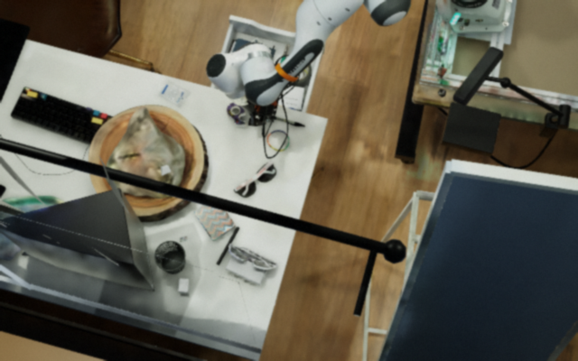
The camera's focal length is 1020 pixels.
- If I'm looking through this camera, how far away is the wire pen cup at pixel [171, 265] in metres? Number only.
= 2.96
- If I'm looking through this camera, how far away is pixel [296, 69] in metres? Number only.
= 2.71
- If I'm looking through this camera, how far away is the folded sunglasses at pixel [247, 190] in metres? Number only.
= 3.00
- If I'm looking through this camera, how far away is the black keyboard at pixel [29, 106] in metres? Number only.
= 3.06
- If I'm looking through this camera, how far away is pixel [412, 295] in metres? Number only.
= 2.69
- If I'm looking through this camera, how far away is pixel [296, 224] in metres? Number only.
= 1.56
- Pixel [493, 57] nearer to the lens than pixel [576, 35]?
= Yes
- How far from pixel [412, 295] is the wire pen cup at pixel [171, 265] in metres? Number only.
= 0.72
